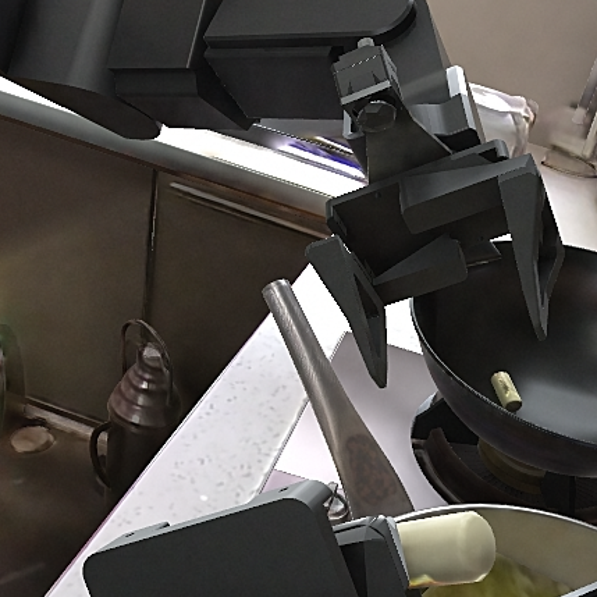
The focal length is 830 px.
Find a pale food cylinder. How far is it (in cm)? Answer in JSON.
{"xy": [439, 546], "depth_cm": 26.0}
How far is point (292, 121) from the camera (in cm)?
143.2
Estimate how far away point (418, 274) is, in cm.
46.0
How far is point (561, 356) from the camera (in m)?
0.885
